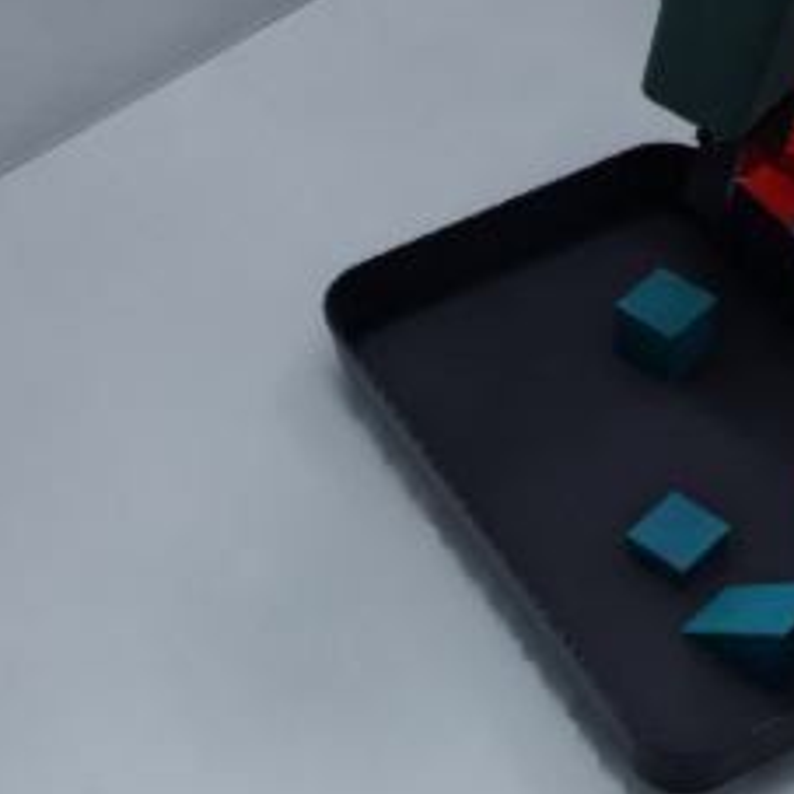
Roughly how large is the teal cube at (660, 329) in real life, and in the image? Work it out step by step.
Physical size ~ 4.0 cm
Opposite edges: (639, 366), (688, 283)
Apparent size = sqrt((688 - 639)**2 + (366 - 283)**2) = 96 px
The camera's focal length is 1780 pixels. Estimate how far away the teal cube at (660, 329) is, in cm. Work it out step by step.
Distance from the camera = focal length * physical size / apparent size = 1780 * 4.0 / 96 = 74.2 cm
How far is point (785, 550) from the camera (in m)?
0.688
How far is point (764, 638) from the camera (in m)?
0.626
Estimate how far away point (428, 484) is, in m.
0.719
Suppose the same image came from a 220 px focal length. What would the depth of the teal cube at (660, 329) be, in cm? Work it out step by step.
Distance from the camera = focal length * physical size / apparent size = 220 * 4.0 / 96 = 9.2 cm
